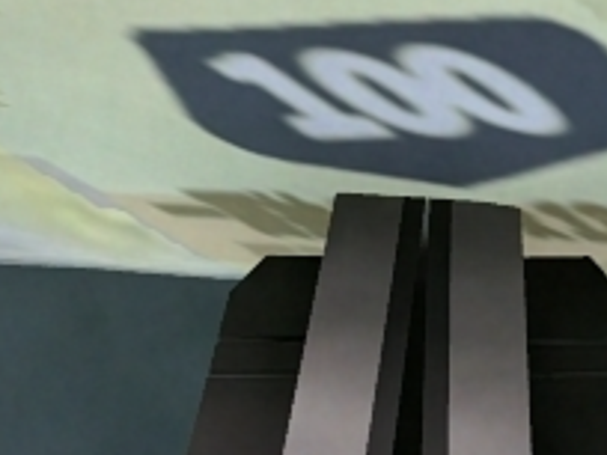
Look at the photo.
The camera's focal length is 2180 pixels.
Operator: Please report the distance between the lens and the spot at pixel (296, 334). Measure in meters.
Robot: approximately 0.150 m
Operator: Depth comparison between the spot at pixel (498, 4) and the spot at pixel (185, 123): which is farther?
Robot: the spot at pixel (185, 123)
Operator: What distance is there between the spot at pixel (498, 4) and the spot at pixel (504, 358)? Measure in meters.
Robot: approximately 0.026 m
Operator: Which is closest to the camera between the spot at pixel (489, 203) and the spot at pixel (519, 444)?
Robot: the spot at pixel (519, 444)
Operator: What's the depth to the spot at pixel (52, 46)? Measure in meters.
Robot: approximately 0.145 m
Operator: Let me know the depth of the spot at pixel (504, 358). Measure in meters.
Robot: approximately 0.139 m
